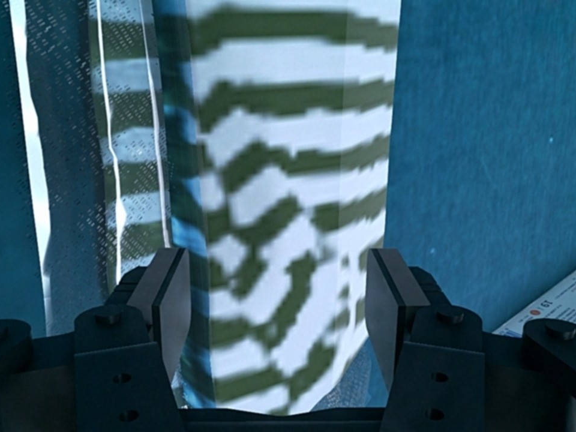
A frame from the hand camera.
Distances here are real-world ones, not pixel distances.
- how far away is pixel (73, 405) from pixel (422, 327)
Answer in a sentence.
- Pixel (73, 405) lies at a distance from pixel (422, 327) of about 0.063 metres.
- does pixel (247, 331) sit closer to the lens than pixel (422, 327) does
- Nope
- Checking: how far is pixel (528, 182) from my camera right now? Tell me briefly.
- Pixel (528, 182) is at a depth of 0.370 metres.
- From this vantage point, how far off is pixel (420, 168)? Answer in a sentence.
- Seen from the camera, pixel (420, 168) lies at a depth of 0.297 metres.
